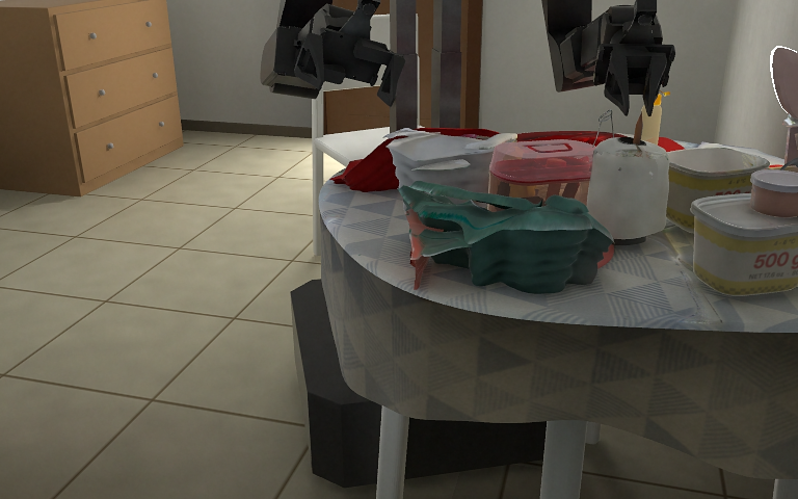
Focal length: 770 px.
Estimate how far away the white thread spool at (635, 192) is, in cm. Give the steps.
Physical span: about 10.1 cm
Edge pixels: (588, 188), (667, 195)
Span in pixels = sqrt((667 - 588)^2 + (195 - 188)^2) = 79 px
Depth = focal length * physical span / span in pixels = 770 * 10.1 / 79 = 98.4 cm
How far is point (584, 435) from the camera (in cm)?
97.6
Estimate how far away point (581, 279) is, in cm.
92.2
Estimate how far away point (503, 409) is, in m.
0.908
